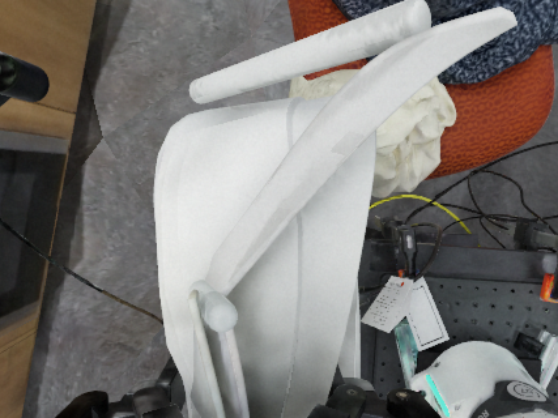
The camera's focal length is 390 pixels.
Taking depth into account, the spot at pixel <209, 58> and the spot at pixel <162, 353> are 1.08 meters apart.
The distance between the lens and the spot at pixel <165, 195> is 0.14 meters.
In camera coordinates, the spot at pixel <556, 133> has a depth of 1.29 meters.
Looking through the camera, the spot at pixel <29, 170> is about 1.06 meters away.
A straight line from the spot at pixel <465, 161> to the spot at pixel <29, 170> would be 1.12 meters long.
